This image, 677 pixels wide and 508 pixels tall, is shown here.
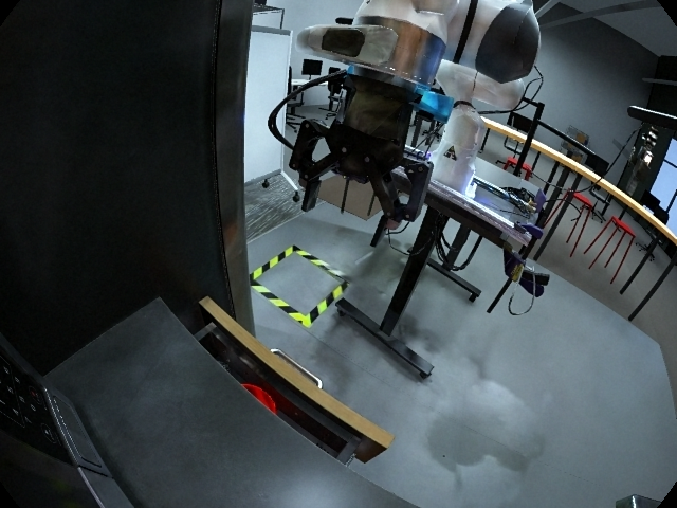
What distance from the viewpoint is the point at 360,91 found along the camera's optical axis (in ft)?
0.684

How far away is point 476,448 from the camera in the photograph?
0.927 metres

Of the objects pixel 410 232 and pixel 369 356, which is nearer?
pixel 369 356

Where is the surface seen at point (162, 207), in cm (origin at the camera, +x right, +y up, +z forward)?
(-20.9, 5.5, 28.5)

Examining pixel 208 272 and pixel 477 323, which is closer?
pixel 208 272

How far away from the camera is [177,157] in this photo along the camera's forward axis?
10.65 inches

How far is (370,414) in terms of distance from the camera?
1043mm

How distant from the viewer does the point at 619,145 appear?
0.510 metres

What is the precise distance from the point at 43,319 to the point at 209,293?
0.887ft

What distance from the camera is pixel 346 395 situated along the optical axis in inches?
43.38

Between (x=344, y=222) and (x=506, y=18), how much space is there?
2.008 m

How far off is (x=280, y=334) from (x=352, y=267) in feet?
2.217

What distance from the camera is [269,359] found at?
34.6 centimetres

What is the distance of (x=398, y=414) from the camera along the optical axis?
3.455 ft

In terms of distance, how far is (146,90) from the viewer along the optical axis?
0.198m

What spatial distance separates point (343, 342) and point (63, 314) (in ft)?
3.994

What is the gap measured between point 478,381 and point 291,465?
1.337 m

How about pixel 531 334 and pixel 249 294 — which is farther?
pixel 531 334

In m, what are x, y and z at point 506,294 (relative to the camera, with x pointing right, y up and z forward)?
(1.221, -0.297, 1.782)

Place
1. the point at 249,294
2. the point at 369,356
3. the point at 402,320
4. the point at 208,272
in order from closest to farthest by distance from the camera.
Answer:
the point at 208,272 < the point at 249,294 < the point at 369,356 < the point at 402,320

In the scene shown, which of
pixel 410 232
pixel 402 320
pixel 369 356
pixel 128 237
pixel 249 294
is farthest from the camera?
pixel 410 232

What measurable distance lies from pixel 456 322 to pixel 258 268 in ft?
3.998

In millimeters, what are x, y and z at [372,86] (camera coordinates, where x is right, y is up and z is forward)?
(29, 140, 204)
